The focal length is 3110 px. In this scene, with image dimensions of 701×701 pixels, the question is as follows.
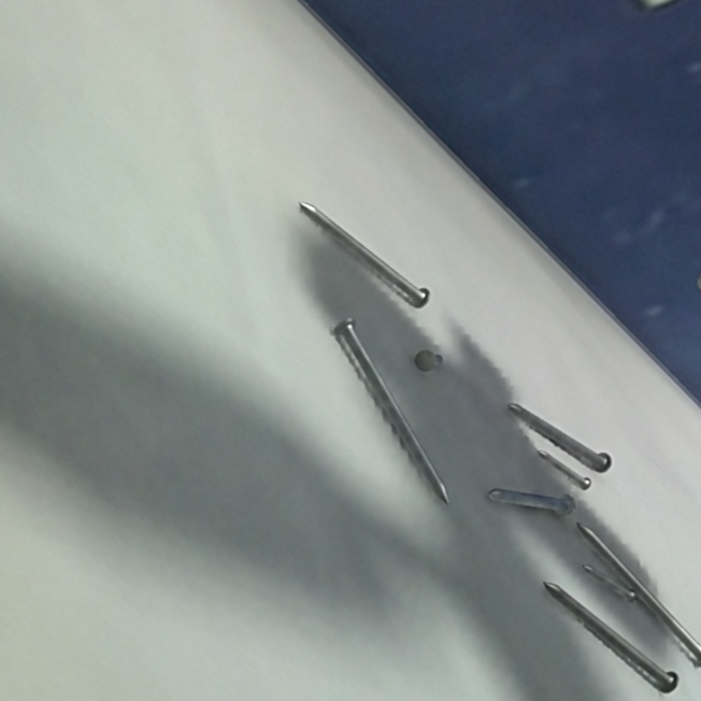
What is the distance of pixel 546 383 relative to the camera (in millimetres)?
996

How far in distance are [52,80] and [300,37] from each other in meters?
0.270

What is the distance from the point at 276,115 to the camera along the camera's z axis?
93.1 centimetres

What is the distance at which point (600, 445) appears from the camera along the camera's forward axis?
1001 mm

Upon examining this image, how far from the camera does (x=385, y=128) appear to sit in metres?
1.043

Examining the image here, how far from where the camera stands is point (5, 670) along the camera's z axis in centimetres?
52.5

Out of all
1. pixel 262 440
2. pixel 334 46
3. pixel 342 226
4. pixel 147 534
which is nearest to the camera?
pixel 147 534

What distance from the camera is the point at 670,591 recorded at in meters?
0.951

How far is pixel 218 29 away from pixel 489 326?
12.9 cm

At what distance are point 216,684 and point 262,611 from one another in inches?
1.92

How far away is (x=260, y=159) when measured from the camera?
34.72 inches

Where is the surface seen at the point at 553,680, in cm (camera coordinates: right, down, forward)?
(5.1, 8.3, 78.8)

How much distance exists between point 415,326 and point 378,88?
0.626 ft

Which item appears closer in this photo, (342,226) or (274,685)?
(274,685)

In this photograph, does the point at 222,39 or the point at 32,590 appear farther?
the point at 222,39

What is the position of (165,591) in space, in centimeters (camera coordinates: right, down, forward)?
(-3.6, 4.7, 60.8)

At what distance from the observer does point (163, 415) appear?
2.211 feet
